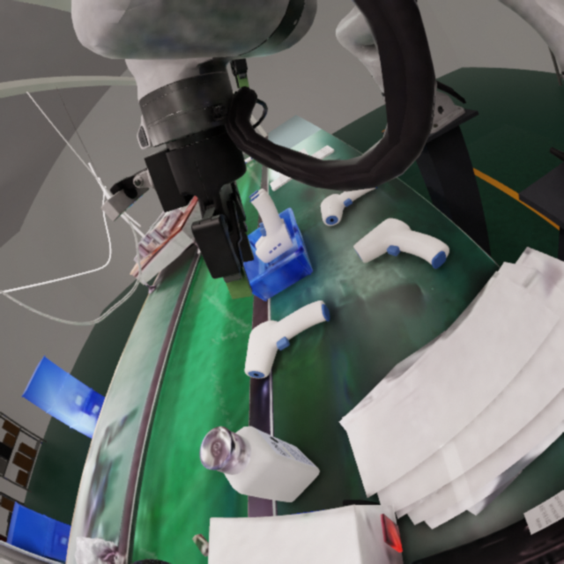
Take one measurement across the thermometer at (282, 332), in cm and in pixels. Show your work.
Real size: about 14.6 cm
Endpoints: (245, 366), (318, 300)
Size in pixels = sqrt((318 - 245)^2 + (366 - 300)^2) = 98 px
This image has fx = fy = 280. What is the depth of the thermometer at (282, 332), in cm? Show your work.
Depth = focal length * real size / size in pixels = 280 * 14.6 / 98 = 41.7 cm
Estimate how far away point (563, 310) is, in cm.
18.1
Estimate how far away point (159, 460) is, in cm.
44.6
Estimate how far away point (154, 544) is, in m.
0.298
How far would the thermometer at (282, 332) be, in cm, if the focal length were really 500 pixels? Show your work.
Depth = focal length * real size / size in pixels = 500 * 14.6 / 98 = 74.5 cm
